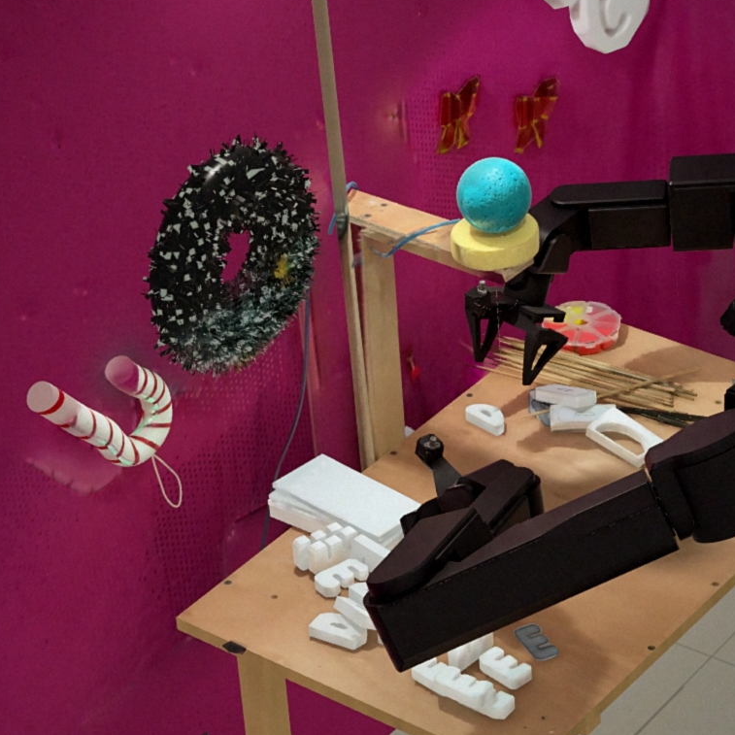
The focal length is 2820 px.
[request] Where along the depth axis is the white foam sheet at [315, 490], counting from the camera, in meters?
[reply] 3.55
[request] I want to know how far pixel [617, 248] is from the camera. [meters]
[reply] 3.63
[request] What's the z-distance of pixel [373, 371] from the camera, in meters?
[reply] 3.61
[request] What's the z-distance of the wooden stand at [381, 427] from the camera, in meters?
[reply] 3.66
